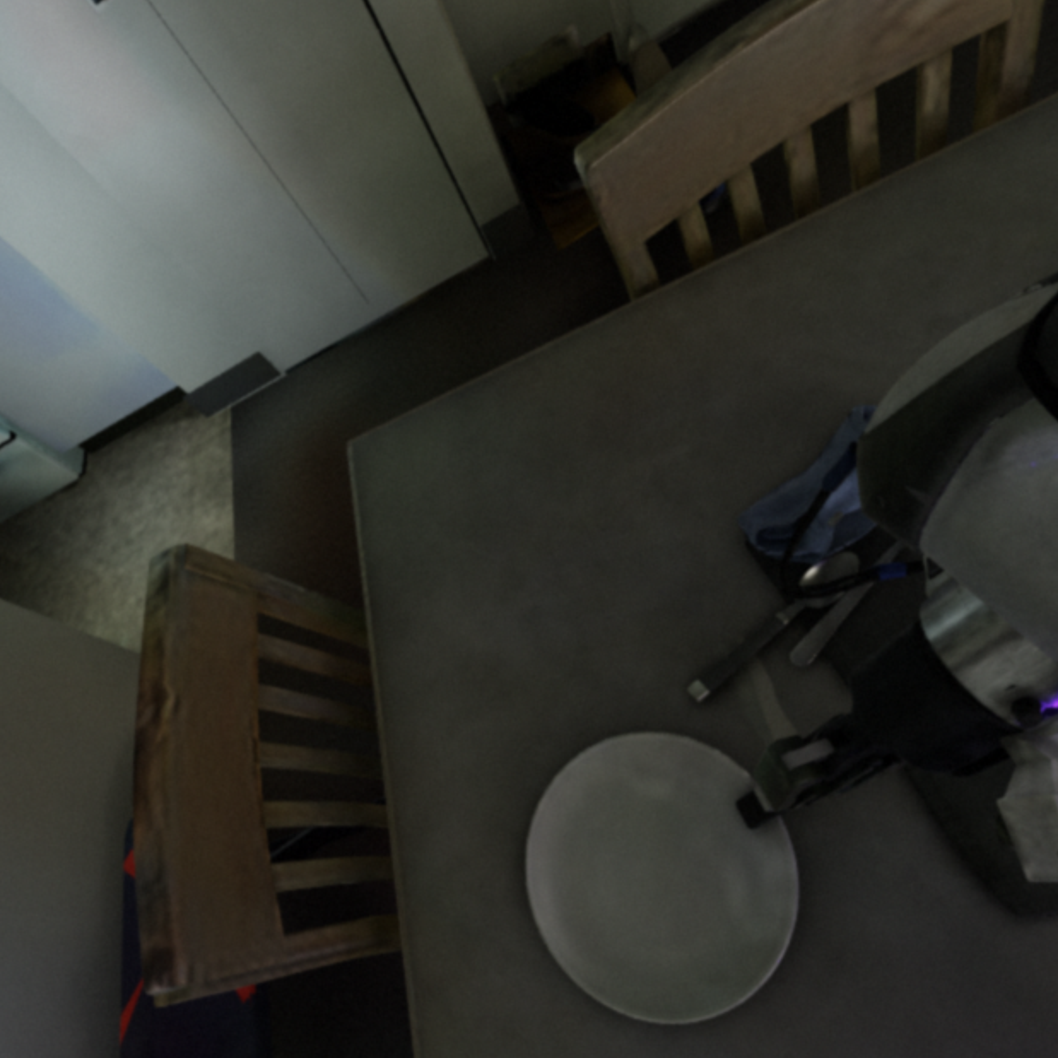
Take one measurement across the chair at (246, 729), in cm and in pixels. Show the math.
Real span ≈ 40.8 cm
Endpoints: (228, 559), (274, 979)
Span in the image = √((274 - 228)² + (979 - 559)²) = 423 px
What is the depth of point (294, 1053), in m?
1.393
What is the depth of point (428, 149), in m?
1.720
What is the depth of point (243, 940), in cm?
56.4
